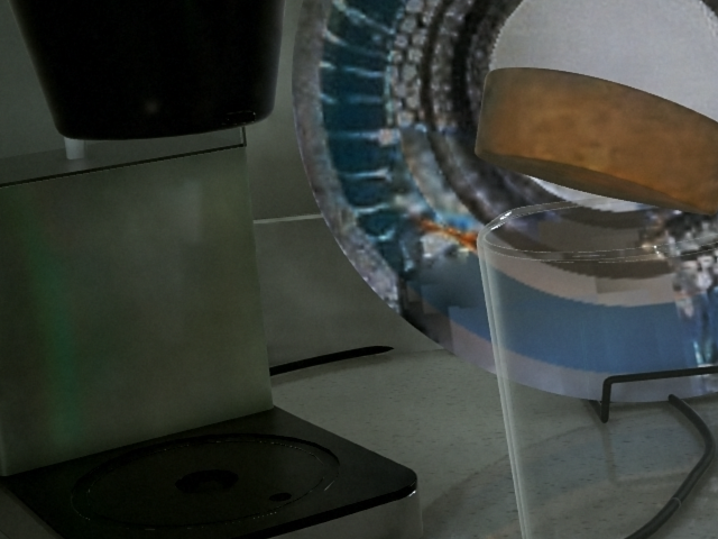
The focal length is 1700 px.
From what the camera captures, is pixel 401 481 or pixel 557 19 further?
pixel 557 19

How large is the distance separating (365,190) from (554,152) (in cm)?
45.4

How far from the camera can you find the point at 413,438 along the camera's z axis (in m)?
1.033

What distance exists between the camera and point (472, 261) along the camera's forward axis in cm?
108.2

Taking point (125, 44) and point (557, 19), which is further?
point (557, 19)

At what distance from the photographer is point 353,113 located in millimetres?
1106

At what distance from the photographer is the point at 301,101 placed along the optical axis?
1.101m

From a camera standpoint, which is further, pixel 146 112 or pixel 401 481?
pixel 401 481

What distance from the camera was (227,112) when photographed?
2.605 ft

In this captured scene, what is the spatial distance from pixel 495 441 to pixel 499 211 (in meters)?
0.162

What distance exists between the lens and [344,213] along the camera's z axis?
1.083 meters

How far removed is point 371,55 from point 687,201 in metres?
0.502

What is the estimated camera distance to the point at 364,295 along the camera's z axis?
121.5 cm

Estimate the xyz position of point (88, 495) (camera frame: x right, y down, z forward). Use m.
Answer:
(-0.137, 0.115, 0.866)

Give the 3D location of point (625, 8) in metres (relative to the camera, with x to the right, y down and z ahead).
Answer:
(0.178, -0.175, 1.134)

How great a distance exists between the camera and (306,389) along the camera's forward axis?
1.158 m
